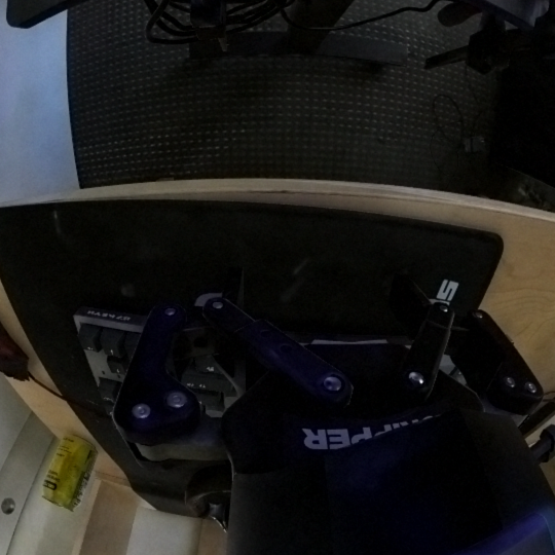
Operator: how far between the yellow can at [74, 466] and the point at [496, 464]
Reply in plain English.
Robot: Straight-line distance, the yellow can at [74, 466] to the point at [496, 464]: 48.8 cm.
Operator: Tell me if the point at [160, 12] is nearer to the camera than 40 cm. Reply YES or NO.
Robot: YES
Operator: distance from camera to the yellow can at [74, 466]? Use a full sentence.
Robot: The yellow can at [74, 466] appears at a camera distance of 28.4 cm.
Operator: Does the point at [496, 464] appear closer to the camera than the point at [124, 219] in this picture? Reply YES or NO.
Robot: YES
